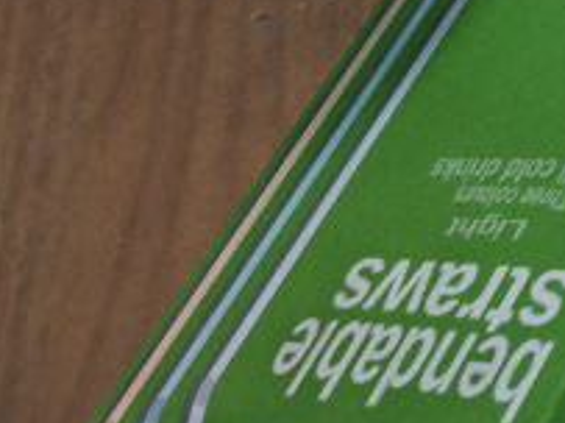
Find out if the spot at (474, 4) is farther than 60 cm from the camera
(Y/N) N
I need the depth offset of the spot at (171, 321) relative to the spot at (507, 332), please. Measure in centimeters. 4.3
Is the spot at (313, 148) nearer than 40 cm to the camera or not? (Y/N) Y
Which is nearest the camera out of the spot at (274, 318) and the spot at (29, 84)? spot at (274, 318)
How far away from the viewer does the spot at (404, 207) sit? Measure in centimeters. 27.1
